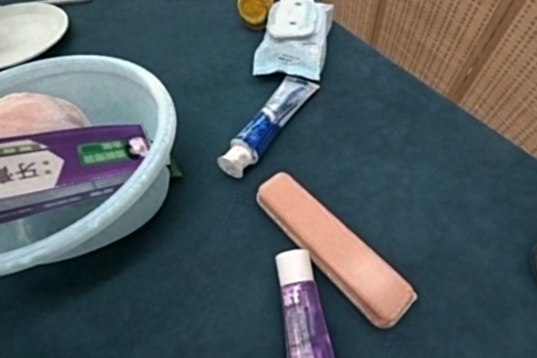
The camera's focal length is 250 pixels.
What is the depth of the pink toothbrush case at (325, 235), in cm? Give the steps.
Physical size ~ 18.8 cm
Edge pixels: (269, 179), (401, 312)
Size in pixels = sqrt((401 - 269)**2 + (312 - 179)**2) = 187 px
Depth = focal length * physical size / size in pixels = 250 * 18.8 / 187 = 25.1 cm
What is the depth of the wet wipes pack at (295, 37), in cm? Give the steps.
Physical size ~ 9.1 cm
Edge pixels: (266, 32), (325, 43)
Size in pixels = sqrt((325 - 266)**2 + (43 - 32)**2) = 60 px
Depth = focal length * physical size / size in pixels = 250 * 9.1 / 60 = 37.9 cm
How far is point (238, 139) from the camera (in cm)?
30.1
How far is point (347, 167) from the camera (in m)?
0.329
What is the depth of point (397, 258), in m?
0.273
